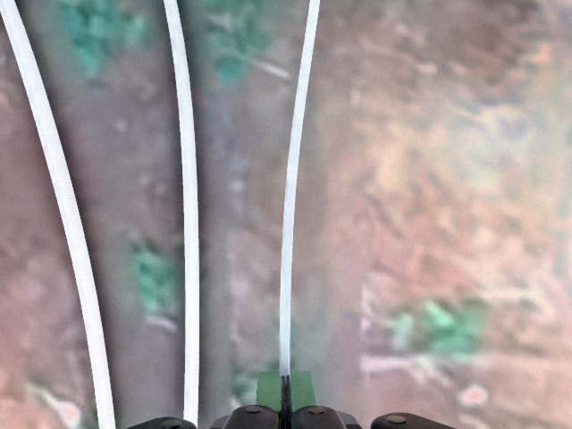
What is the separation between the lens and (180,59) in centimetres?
22.7

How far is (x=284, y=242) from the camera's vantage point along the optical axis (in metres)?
0.16

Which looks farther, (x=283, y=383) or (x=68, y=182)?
(x=68, y=182)

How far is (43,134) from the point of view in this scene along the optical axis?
22.4cm

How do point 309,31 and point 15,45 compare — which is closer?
point 309,31

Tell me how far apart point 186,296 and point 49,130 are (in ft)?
0.33

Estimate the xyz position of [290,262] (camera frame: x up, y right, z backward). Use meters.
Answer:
(-0.015, 0.001, -0.158)

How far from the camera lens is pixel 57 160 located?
228 mm

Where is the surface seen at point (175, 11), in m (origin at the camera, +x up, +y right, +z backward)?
(0.096, -0.052, -0.232)

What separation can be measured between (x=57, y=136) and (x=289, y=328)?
153 mm

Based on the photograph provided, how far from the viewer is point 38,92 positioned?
0.23m

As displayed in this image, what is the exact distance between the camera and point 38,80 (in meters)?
0.23

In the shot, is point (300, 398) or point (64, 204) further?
point (64, 204)

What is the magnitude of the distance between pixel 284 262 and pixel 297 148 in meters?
0.04

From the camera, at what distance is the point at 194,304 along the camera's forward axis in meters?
0.22

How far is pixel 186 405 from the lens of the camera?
0.22m

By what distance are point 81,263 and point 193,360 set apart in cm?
6.8
